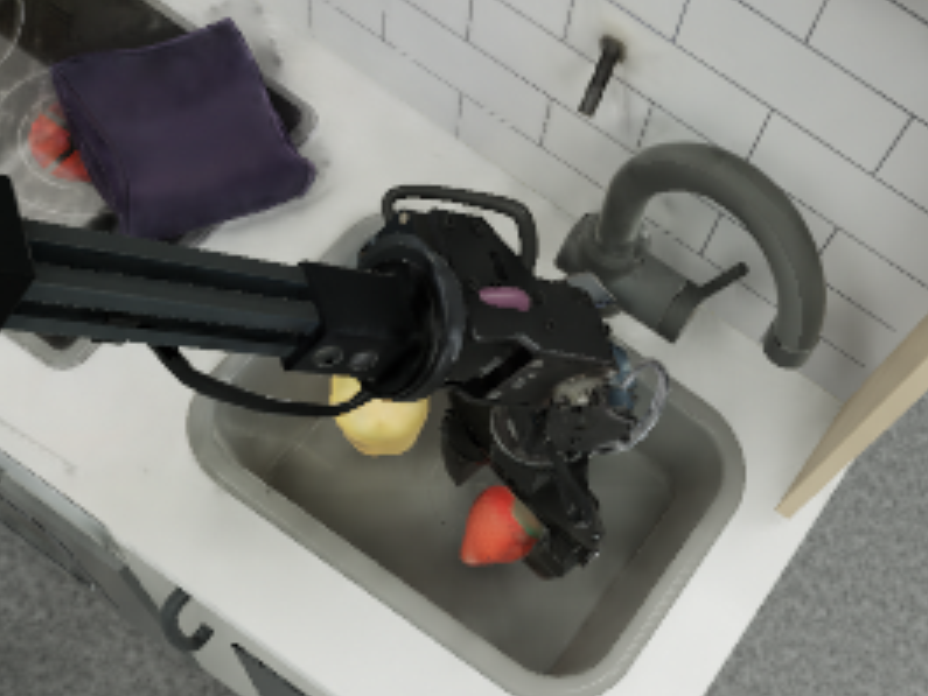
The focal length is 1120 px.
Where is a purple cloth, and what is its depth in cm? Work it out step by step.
Location: (201, 124)
Endpoints: (84, 161), (269, 100)
Apparent size = √((269 - 84)² + (161 - 100)²) = 195 px
Actual size ≈ 9.5 cm
Distance = focal length · actual size / apparent size = 1120 · 9.5 / 195 = 54.6 cm
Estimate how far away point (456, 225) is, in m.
0.362
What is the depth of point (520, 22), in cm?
50.1
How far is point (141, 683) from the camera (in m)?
1.082
